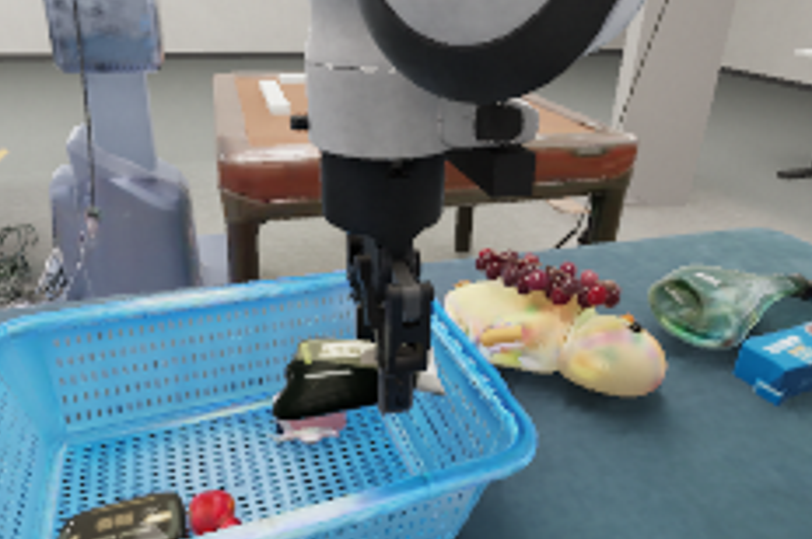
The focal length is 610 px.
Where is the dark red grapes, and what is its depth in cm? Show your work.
Location: (495, 264)
Opposite edges: (476, 263), (618, 298)
Size in pixels = sqrt((618 - 476)^2 + (298 - 263)^2) = 146 px
Physical size ≈ 14.4 cm
Depth = focal length * physical size / size in pixels = 610 * 14.4 / 146 = 60.2 cm
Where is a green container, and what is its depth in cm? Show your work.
Location: (705, 309)
Opposite edges: (648, 300), (762, 313)
Size in pixels = sqrt((762 - 648)^2 + (313 - 300)^2) = 115 px
Physical size ≈ 12.8 cm
Depth = focal length * physical size / size in pixels = 610 * 12.8 / 115 = 67.9 cm
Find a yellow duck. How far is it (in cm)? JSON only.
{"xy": [565, 344], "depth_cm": 56.4}
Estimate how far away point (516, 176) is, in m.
0.343
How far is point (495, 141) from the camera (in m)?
0.347
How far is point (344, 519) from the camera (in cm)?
32.0
